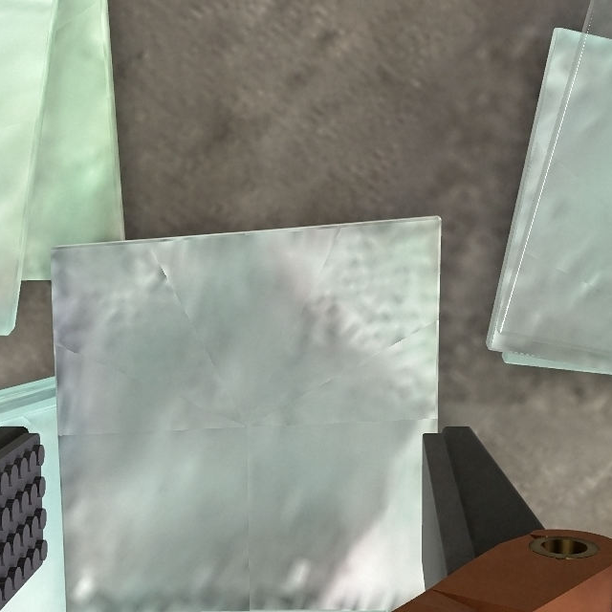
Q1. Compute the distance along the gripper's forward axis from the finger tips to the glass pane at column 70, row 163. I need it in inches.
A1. Roughly 1.2 in.

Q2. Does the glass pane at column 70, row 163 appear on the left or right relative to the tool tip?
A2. Left, I think.

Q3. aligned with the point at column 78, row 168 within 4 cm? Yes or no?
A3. no

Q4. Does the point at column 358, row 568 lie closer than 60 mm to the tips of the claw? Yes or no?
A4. yes

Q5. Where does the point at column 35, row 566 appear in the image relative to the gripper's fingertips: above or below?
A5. In the image, the point at column 35, row 566 is below the gripper's fingertips.

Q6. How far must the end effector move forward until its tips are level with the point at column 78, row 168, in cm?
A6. About 3.0 cm, forward only.

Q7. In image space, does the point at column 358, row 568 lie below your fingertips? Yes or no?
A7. Yes.

